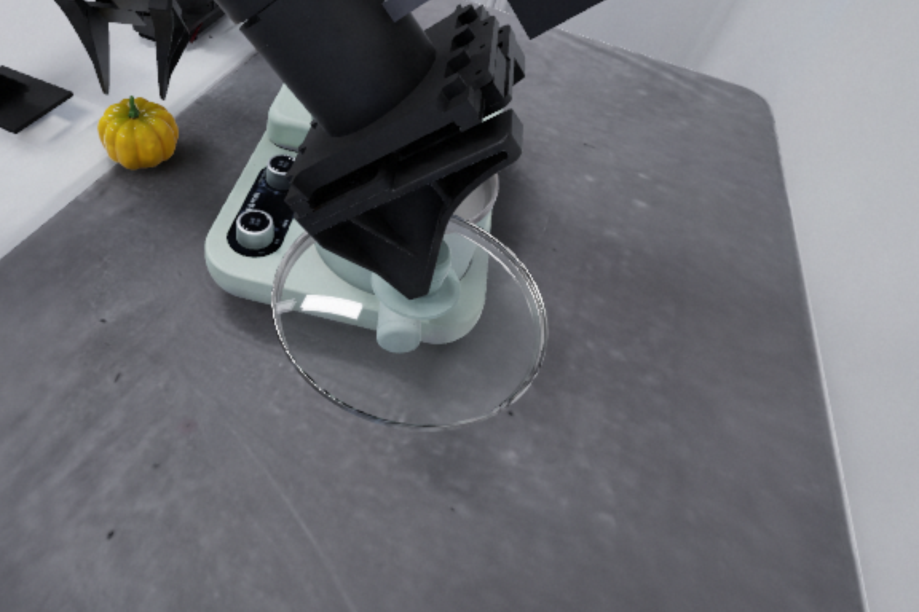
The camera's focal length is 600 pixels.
To pick up the yellow pumpkin, how wide is it across? Roughly is fine.

3 inches

What's the z-distance of the yellow pumpkin from the camera? Roughly is fine.

25 inches

